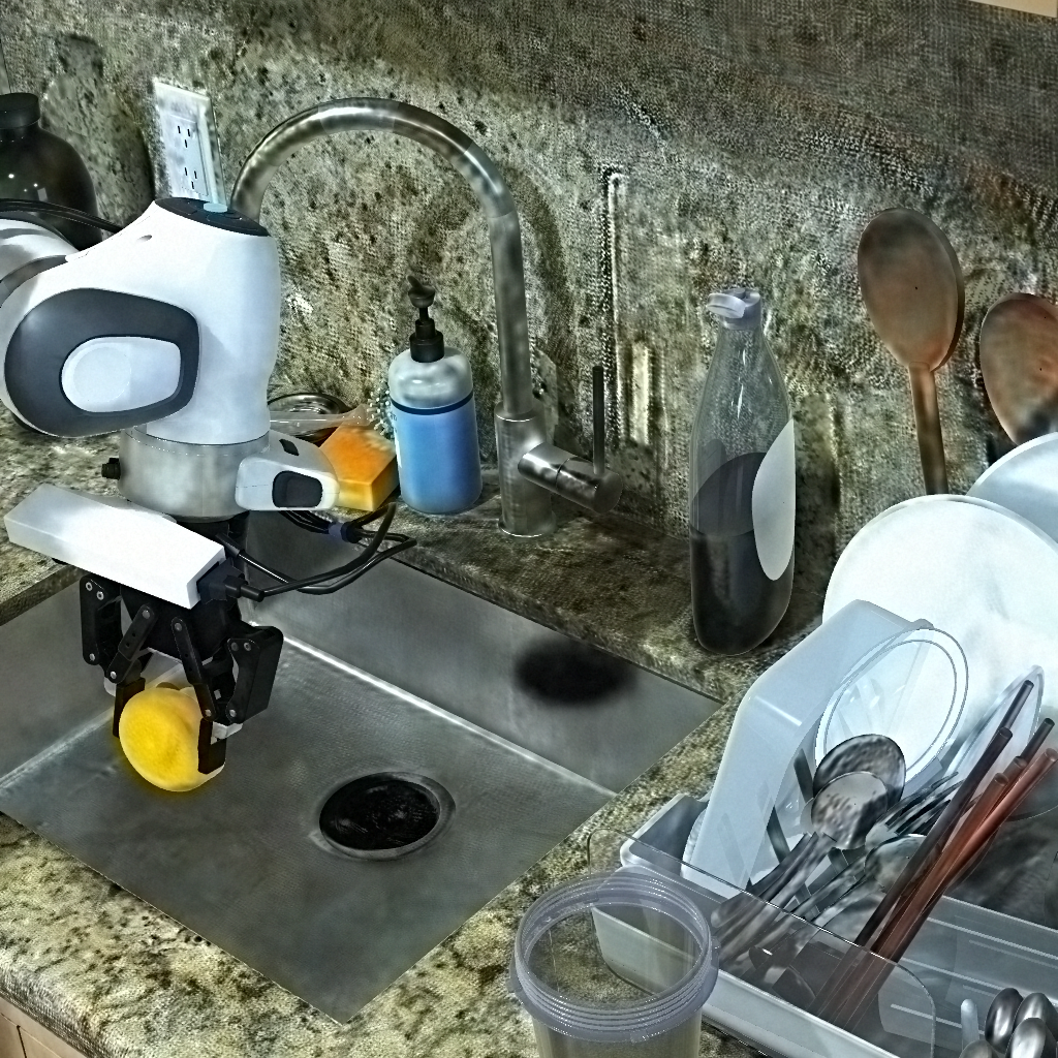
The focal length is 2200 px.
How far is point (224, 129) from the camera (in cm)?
182.8
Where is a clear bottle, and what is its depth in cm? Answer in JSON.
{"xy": [747, 459], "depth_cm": 146.2}
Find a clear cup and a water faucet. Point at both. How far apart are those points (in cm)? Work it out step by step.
Clear cup: pixel (616, 1001), depth ~ 117.9 cm
Water faucet: pixel (522, 514), depth ~ 168.6 cm
Gap in the image plane ~ 27.0 cm
Depth gap = 168.6 - 117.9 = 50.7 cm
Straight-line distance = sqrt(gap in the image plane**2 + depth gap**2) = sqrt(27.0**2 + 50.7**2) = 57.4 cm
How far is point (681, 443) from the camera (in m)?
1.633
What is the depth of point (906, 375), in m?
1.458
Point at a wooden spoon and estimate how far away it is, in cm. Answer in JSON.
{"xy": [896, 255], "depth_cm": 133.4}
